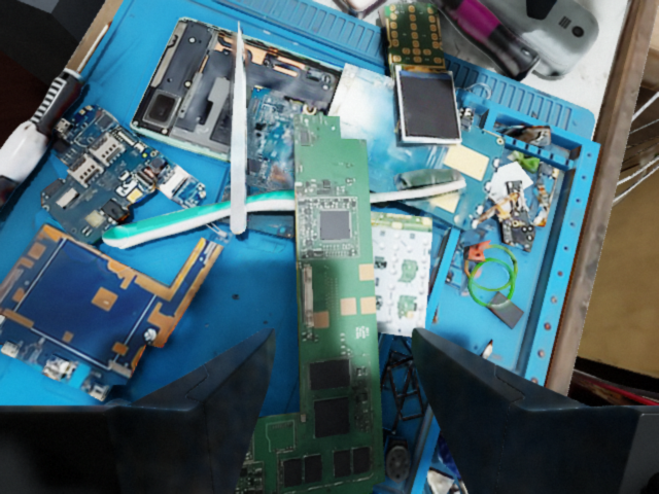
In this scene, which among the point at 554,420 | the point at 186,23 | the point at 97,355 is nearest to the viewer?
the point at 554,420

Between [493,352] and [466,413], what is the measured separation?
0.11 meters

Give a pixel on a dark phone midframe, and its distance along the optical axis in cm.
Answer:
[180,101], 16.0 cm

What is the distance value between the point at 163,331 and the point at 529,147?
24.2 centimetres

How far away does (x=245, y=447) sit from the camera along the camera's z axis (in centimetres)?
7.9

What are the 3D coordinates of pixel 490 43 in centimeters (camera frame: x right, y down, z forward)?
(10.4, -13.1, 17.7)

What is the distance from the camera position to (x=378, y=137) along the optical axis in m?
0.16

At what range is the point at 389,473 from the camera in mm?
143

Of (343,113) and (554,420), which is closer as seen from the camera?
(554,420)

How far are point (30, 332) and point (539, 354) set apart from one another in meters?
0.27

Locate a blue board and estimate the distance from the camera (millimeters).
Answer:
[59,302], 144 millimeters

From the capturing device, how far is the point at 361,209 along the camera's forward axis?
143mm

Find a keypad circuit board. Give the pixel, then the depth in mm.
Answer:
(424, 63), 172 mm

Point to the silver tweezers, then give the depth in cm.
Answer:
(242,176), 14.4 cm

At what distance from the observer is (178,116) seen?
16.0cm

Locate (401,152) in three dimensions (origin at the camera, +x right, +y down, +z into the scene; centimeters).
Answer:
(4.2, -5.5, 15.9)

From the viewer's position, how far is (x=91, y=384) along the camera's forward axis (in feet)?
0.46

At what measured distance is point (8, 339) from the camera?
14.1 cm

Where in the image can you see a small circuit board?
(170, 181)

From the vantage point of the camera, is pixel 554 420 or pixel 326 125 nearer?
pixel 554 420

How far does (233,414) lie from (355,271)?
85 mm

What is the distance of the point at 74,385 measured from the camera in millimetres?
140
